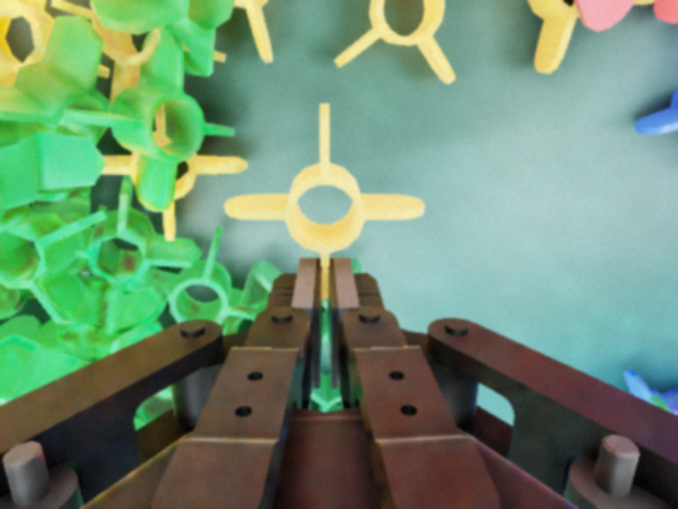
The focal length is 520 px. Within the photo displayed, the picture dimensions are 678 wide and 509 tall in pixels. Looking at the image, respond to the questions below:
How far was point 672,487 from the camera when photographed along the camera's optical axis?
0.075 m

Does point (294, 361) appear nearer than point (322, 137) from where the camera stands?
Yes

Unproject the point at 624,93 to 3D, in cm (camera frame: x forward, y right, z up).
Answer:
(19.4, 10.7, 6.0)

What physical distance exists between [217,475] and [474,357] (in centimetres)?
5.6

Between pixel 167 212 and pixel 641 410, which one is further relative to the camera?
pixel 167 212

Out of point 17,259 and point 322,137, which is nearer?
point 322,137

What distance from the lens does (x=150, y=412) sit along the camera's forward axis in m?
0.187

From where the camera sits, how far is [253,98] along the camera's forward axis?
0.189 metres

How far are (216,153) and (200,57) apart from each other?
4.4 cm

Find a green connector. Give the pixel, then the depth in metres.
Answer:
(125,125), 0.147 metres

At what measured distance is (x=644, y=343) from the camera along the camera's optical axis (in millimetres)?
235

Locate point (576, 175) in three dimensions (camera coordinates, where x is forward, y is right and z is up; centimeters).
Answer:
(20.5, 9.4, 3.1)

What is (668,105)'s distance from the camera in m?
0.197

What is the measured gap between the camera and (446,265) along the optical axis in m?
0.217

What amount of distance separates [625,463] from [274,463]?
0.166ft

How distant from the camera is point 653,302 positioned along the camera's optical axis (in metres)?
0.227

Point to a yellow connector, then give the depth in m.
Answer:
(350, 229), 0.145 m

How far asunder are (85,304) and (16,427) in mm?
110

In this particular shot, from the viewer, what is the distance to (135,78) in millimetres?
172
